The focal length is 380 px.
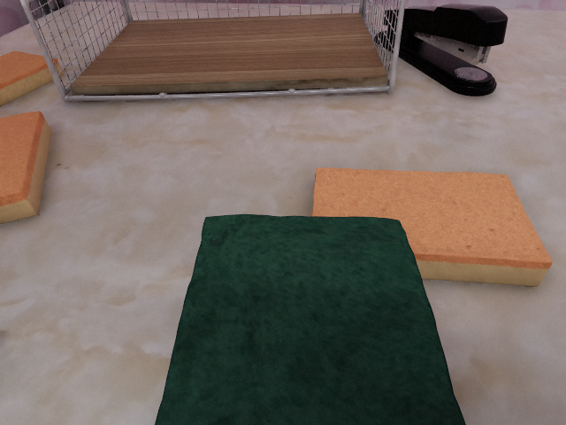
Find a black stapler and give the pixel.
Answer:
(428, 30)

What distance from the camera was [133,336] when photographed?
7.07 inches

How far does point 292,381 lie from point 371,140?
9.04 inches

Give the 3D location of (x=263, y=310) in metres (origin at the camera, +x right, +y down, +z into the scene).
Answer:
(-0.005, 0.027, 0.107)

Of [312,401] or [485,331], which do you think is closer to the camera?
[312,401]

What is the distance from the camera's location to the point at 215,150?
0.289m

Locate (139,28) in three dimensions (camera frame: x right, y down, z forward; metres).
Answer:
(-0.171, -0.219, 0.458)

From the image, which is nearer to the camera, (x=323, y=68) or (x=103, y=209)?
(x=103, y=209)

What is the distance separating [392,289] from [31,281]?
19.1 cm

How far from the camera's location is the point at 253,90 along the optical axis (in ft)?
1.177

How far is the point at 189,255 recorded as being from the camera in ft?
0.703

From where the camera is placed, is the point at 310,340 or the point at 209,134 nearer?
the point at 310,340

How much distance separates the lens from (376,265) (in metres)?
0.117

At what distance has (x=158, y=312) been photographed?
18.8cm

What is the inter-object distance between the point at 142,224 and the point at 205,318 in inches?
5.73

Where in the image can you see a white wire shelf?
(399, 26)

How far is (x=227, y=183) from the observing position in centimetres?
26.0

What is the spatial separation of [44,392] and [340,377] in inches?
5.44

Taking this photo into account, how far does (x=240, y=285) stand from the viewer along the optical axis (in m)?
0.113
